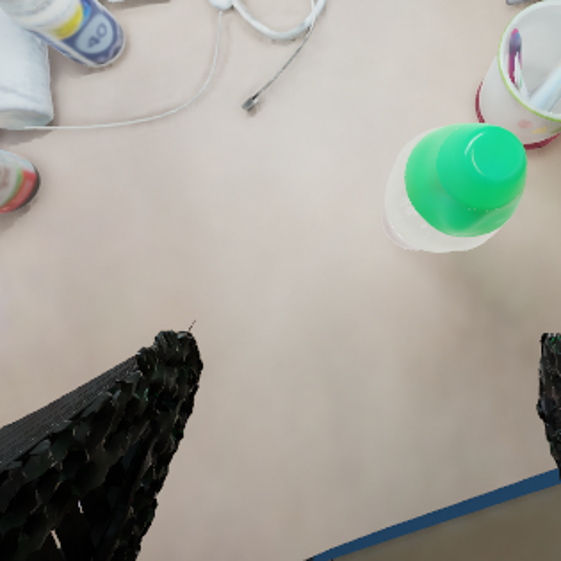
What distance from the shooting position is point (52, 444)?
0.073 meters

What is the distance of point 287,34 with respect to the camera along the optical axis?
34.5cm

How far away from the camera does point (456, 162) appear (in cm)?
12.1

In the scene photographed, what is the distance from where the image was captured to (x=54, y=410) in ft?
0.255

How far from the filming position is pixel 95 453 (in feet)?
0.261

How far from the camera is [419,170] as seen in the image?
0.490ft

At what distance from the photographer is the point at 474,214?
0.440 feet

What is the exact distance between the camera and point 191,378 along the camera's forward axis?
10.9 centimetres

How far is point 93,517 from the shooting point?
9.3cm
